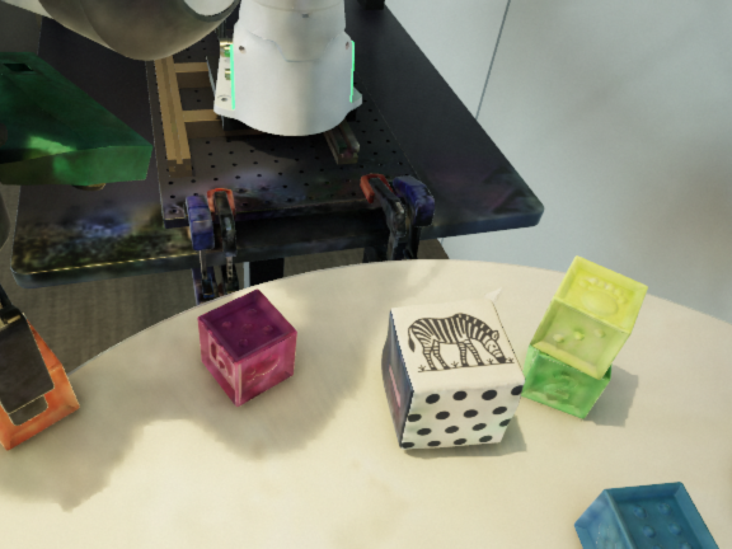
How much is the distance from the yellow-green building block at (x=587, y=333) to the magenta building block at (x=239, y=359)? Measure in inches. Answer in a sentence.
The real-world distance between the yellow-green building block at (x=587, y=333) and the magenta building block at (x=239, y=359) is approximately 9.6 inches.
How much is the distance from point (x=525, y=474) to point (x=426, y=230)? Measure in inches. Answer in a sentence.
The real-world distance between point (x=525, y=474) and point (x=426, y=230) is approximately 12.9 inches.
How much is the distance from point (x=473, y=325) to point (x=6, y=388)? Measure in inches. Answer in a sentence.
The real-world distance between point (x=473, y=325) and point (x=6, y=388) is approximately 11.5 inches.
